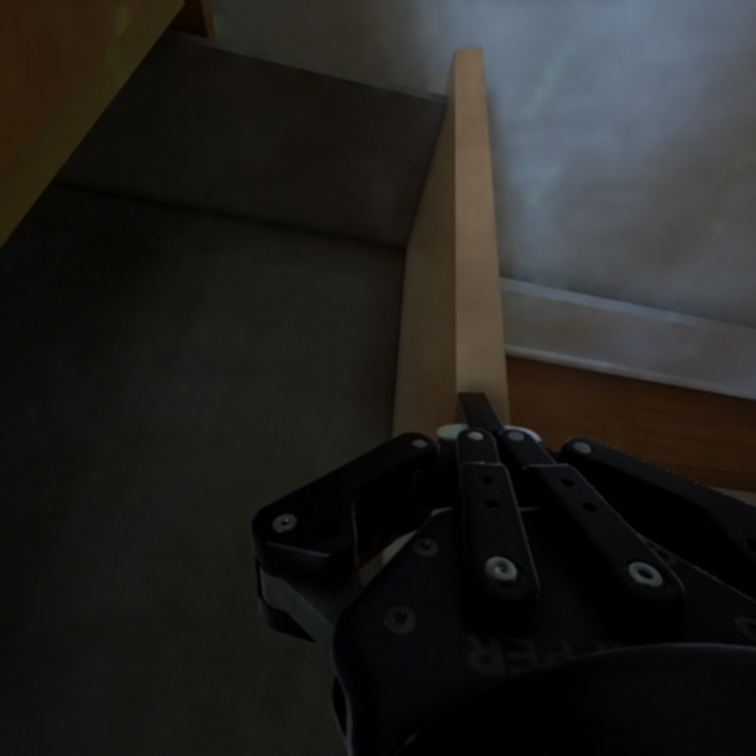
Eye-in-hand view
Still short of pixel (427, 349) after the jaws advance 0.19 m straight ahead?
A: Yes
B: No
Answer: B
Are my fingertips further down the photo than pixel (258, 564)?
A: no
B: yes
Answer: A
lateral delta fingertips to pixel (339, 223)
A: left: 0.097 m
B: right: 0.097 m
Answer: A
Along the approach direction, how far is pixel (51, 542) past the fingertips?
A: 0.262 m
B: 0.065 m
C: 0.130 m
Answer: B
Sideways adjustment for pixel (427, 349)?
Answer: left: 0.010 m
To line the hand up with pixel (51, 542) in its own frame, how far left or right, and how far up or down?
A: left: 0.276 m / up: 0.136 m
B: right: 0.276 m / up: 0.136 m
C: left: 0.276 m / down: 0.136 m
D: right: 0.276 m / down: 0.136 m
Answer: C
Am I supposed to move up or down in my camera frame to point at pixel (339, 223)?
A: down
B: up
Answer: B
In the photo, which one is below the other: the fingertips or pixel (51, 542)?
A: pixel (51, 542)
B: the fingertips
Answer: A
